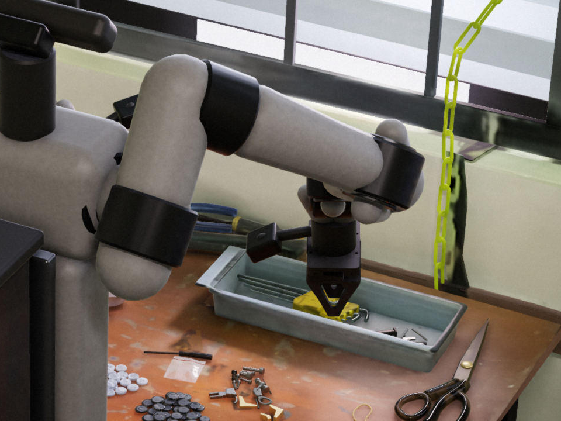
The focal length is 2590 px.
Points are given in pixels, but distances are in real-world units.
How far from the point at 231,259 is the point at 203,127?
0.787m

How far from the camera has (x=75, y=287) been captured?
274.1 centimetres

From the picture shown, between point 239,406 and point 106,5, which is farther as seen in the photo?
point 106,5

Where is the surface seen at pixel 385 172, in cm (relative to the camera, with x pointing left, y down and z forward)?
(-11.3, -4.1, 278.7)

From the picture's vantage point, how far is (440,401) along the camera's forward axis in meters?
3.228

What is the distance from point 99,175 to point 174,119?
0.101 meters

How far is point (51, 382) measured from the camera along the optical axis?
2.793 metres

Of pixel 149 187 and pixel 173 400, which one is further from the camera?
pixel 173 400

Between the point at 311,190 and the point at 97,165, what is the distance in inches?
18.50

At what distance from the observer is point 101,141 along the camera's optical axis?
270.5 cm

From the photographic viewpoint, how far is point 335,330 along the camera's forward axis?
333.1cm

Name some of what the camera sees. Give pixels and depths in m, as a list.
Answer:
- black handled scissors [442, 393]: 3.250 m
- blue handled pliers [227, 212]: 3.582 m
- small clear zip bag [189, 373]: 3.274 m

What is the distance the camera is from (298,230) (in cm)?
323.4

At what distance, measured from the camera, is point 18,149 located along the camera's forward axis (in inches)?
106.16

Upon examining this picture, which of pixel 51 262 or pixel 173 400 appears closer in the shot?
pixel 51 262

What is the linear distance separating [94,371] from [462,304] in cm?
69.5

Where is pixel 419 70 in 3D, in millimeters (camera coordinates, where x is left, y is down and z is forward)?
(-187, -188, 3473)

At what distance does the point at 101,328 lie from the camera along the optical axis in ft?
9.256
